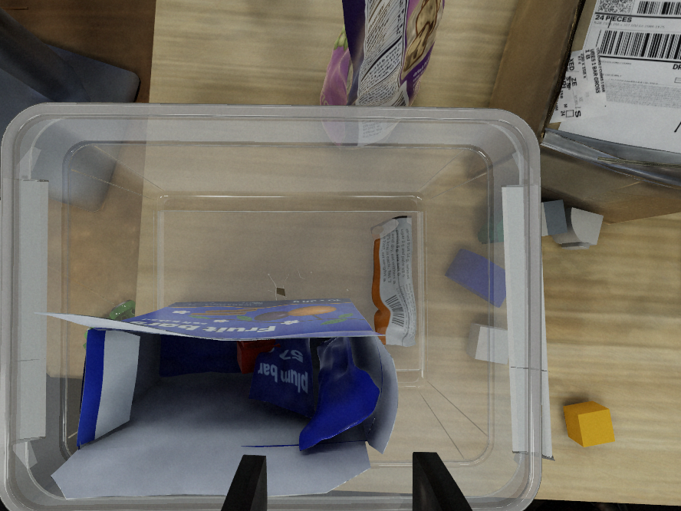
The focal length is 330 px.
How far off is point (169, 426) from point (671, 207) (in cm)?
42.3

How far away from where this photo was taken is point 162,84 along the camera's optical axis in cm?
32.8

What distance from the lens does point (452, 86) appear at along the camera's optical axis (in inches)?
13.94

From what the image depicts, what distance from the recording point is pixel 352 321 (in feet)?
0.74

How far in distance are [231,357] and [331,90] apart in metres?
0.25

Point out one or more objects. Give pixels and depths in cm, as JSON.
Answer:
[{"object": "packet", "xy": [277, 371], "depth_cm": 24.5}, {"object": "snack bar", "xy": [395, 248], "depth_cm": 33.5}, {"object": "orange block", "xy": [580, 418], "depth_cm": 33.0}]

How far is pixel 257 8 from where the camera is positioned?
13.34 inches

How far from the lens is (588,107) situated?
284 millimetres

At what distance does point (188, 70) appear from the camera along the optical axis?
33.1 centimetres

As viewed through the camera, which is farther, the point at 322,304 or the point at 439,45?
the point at 439,45

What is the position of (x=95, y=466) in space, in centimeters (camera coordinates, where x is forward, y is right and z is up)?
(17.0, -13.5, -11.6)

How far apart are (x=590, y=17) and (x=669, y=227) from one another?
9.17 inches

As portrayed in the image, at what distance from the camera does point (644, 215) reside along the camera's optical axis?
316 millimetres

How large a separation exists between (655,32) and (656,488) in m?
0.44

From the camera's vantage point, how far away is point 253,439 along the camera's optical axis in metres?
0.20

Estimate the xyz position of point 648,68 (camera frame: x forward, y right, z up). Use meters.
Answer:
(0.280, 0.245, 0.149)

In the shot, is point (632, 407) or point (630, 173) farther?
point (632, 407)

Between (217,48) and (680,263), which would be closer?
(217,48)
